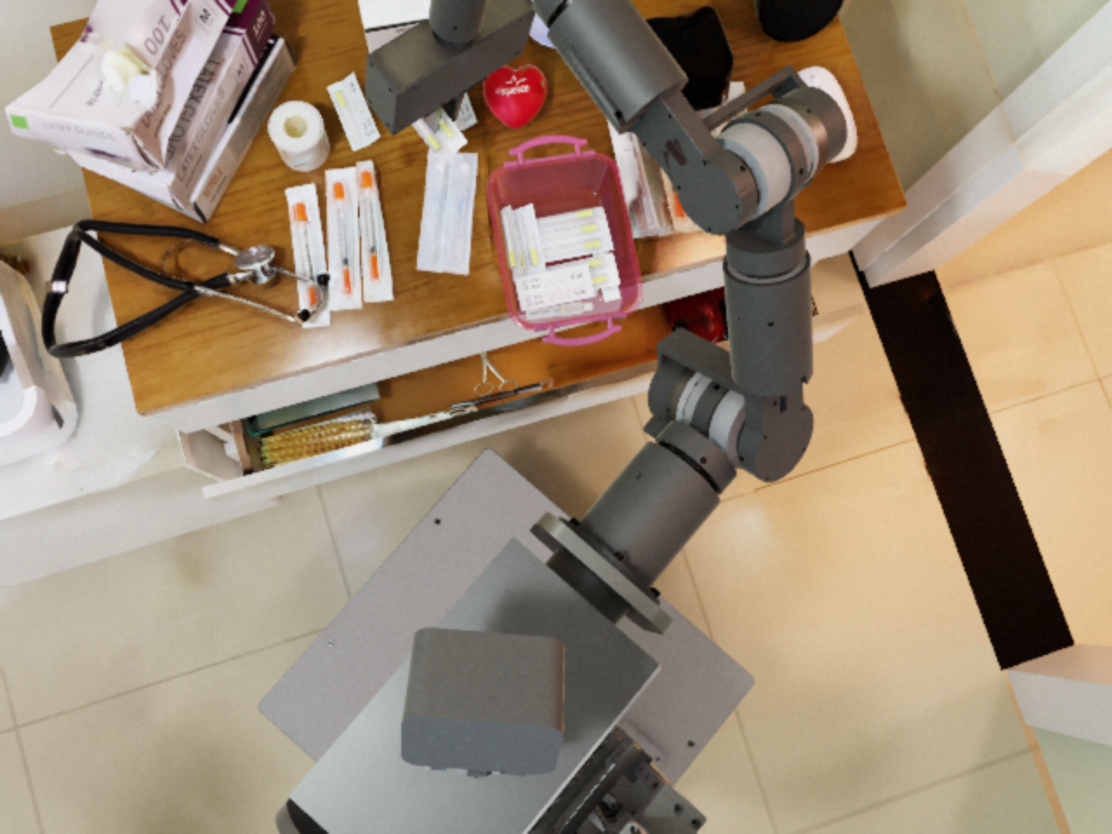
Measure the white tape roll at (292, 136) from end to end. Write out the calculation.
True size ≈ 7.8 cm
Endpoints: (283, 102), (316, 168)
Apparent size = √((316 − 283)² + (168 − 102)²) = 74 px
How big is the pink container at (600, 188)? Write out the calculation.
True size ≈ 22.6 cm
Endpoints: (543, 135), (584, 343)
Apparent size = √((584 − 543)² + (343 − 135)²) = 212 px
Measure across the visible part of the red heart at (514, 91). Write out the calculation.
True size ≈ 7.0 cm
Endpoints: (493, 113), (538, 68)
Apparent size = √((538 − 493)² + (113 − 68)²) = 64 px
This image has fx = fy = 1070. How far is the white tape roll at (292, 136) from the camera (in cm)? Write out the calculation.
Depth = focal length × true size ÷ apparent size = 1070 × 7.8 ÷ 74 = 112.8 cm
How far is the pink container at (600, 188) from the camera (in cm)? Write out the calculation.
Depth = focal length × true size ÷ apparent size = 1070 × 22.6 ÷ 212 = 114.1 cm
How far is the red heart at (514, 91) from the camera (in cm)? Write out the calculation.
Depth = focal length × true size ÷ apparent size = 1070 × 7.0 ÷ 64 = 117.0 cm
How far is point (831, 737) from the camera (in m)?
2.017
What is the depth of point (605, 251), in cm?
118.5
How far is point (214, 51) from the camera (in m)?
1.073
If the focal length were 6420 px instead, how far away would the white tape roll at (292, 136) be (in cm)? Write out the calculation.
Depth = focal length × true size ÷ apparent size = 6420 × 7.8 ÷ 74 = 676.7 cm
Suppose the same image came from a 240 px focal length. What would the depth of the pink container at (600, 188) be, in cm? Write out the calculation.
Depth = focal length × true size ÷ apparent size = 240 × 22.6 ÷ 212 = 25.6 cm
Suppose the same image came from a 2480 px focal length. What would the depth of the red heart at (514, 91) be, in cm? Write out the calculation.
Depth = focal length × true size ÷ apparent size = 2480 × 7.0 ÷ 64 = 271.2 cm
